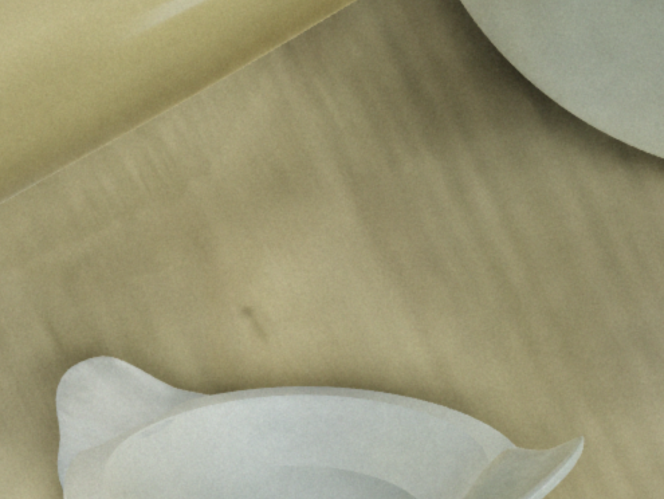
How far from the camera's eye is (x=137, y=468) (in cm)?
14.1

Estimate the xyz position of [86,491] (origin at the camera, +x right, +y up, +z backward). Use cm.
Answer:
(-3.7, -3.7, -12.3)

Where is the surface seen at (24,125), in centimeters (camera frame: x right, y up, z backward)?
(-3.5, 1.4, -9.4)

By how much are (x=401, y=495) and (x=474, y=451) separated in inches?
0.70

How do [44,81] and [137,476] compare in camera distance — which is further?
[137,476]

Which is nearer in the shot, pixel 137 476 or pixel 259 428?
pixel 137 476

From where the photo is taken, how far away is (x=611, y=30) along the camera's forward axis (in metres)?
0.131

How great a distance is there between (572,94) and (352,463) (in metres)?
0.083

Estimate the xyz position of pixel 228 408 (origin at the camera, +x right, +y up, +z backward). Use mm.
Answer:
(-21, -32, -162)

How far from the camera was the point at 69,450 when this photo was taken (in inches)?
5.41

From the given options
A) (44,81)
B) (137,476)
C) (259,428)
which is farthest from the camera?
(259,428)

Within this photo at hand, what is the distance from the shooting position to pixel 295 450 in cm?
16.0

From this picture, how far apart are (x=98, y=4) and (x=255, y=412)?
0.093m

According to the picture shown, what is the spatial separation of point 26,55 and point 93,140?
0.043 ft

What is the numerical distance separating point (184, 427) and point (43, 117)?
0.256 feet

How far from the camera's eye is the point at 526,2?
5.69 inches

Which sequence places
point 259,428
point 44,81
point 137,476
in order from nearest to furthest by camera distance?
point 44,81
point 137,476
point 259,428

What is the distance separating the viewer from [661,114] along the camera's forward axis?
0.482 feet

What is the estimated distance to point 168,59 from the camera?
0.324 feet

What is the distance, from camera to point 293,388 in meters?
0.171

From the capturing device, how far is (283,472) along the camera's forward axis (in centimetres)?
15.8

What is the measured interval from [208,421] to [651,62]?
0.102 meters
